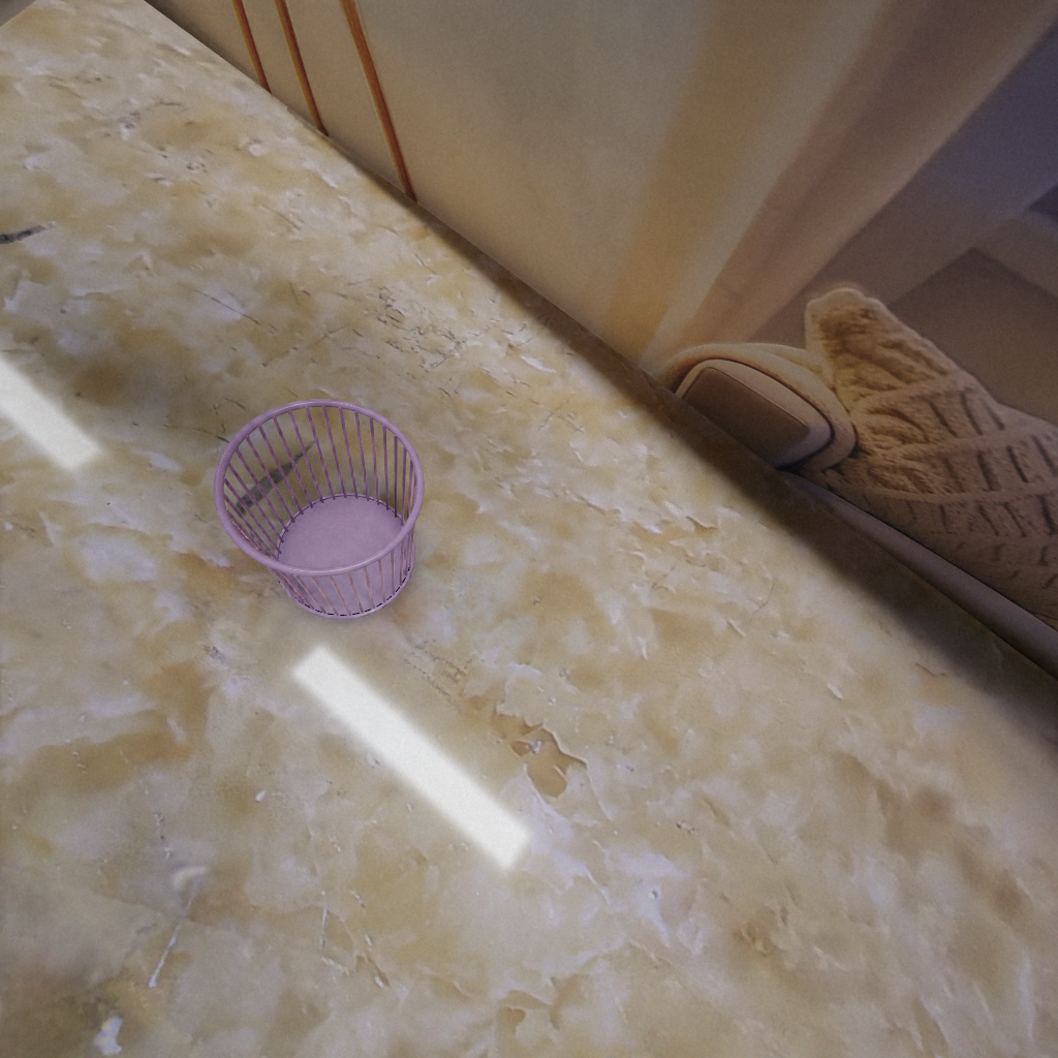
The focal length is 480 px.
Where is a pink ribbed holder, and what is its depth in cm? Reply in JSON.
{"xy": [361, 538], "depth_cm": 28.6}
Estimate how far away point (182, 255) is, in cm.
32.6
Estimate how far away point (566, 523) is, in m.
0.327
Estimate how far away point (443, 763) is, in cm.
25.8
